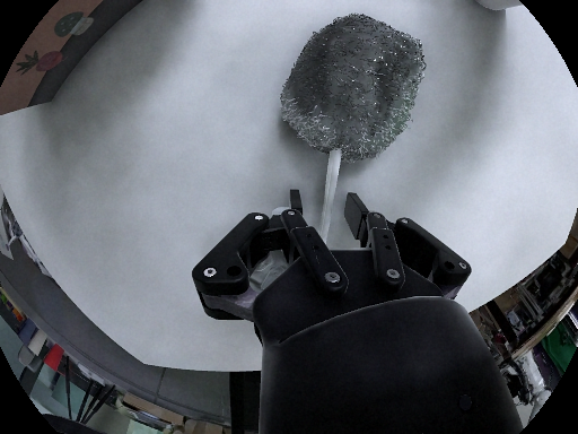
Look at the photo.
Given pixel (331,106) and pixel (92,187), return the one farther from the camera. pixel (92,187)
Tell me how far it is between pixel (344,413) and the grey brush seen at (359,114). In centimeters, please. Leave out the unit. 12.0
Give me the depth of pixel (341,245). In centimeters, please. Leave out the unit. 20.2
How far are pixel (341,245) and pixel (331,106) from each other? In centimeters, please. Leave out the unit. 13.4
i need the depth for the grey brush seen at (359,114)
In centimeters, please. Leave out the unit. 10.3
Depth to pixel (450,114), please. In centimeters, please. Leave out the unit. 13.6
